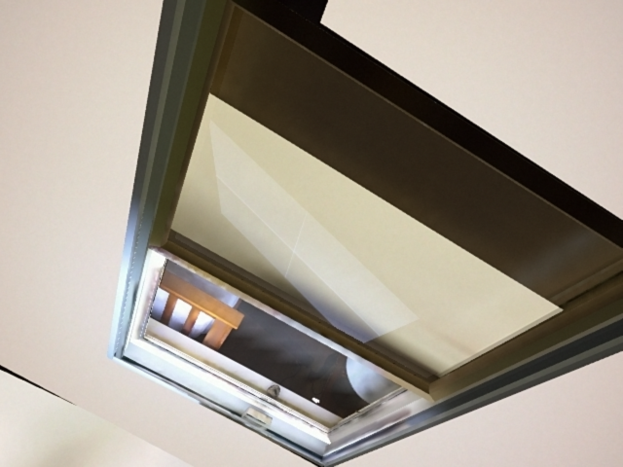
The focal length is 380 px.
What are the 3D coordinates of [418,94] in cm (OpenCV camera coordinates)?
(15.5, -20.2, 54.5)

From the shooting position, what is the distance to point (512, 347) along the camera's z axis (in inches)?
32.68

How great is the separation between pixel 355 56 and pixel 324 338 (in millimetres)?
700

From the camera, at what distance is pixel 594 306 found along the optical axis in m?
0.70

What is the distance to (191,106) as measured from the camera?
2.178 feet

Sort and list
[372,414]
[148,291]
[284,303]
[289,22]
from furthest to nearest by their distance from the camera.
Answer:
[372,414]
[148,291]
[284,303]
[289,22]

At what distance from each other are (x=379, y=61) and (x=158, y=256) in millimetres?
794

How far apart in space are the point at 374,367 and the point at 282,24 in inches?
33.14

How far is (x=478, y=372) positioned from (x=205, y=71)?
880 mm

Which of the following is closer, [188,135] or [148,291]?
[188,135]

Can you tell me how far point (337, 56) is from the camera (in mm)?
544

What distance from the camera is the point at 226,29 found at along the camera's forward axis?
1.887ft

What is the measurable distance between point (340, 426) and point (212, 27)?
1.35m

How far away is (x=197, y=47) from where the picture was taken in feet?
1.95

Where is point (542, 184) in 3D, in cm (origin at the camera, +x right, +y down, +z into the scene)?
(35.5, -7.5, 57.6)

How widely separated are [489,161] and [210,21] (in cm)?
47.3

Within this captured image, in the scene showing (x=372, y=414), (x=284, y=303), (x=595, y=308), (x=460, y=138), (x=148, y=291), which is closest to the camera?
(x=460, y=138)

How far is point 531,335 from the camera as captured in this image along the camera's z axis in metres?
0.80

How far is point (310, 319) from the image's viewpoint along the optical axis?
1.00 m

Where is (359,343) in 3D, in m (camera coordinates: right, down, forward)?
(0.132, 0.302, 1.027)

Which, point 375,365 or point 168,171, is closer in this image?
point 168,171

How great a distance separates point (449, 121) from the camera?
556 mm

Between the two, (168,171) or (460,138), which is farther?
(168,171)
